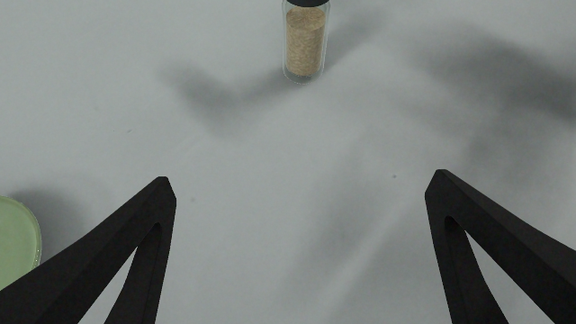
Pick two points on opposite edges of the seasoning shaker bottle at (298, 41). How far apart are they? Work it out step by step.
Real size ~ 3.6 cm
Opposite edges: (282, 41), (326, 41)
Apparent size = 326 - 282 = 44 px
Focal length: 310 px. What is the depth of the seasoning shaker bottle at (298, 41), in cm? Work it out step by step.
Distance = focal length * real size / apparent size = 310 * 3.6 / 44 = 25.4 cm
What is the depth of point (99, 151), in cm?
25.2
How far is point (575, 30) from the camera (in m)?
0.325
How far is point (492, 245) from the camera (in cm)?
7.5
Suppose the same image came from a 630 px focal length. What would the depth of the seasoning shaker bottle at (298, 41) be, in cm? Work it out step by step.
Distance = focal length * real size / apparent size = 630 * 3.6 / 44 = 51.5 cm
